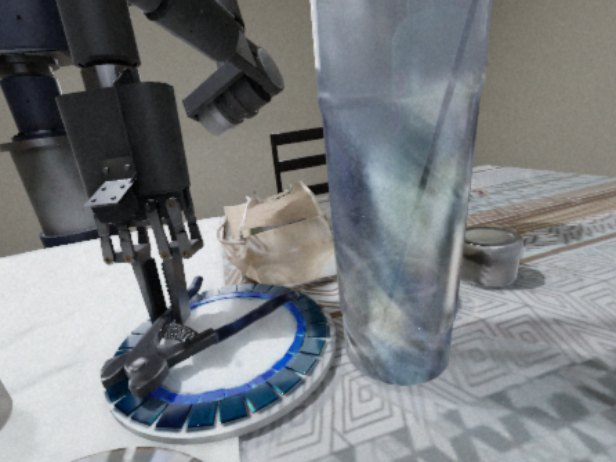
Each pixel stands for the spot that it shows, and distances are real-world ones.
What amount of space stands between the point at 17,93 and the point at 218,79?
1.460ft

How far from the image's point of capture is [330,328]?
0.29m

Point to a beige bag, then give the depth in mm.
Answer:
(299, 253), 387 mm

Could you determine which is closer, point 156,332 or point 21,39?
point 156,332

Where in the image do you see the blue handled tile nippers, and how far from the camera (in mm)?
(148, 374), 221 mm

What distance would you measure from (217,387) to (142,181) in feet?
0.56

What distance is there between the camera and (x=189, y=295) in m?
0.34

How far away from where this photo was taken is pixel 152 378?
216 millimetres

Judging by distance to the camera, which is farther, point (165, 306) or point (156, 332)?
point (165, 306)

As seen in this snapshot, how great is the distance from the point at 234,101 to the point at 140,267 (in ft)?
1.10

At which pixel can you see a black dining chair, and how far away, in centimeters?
(296, 137), 131.5 centimeters

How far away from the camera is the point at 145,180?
0.827 feet

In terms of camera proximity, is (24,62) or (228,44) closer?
(228,44)

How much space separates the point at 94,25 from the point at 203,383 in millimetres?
271

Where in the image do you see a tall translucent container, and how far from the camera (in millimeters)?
(399, 31), 156 millimeters

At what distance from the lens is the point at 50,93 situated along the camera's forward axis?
63.9cm

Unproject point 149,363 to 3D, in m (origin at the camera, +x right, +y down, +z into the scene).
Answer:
(-0.123, 0.104, 0.232)

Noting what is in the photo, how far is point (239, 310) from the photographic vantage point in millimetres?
332

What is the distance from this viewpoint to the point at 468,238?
14.18 inches

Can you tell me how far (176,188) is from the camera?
0.26m

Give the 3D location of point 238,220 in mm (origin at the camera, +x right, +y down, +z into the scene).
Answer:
(-116, -10, 509)
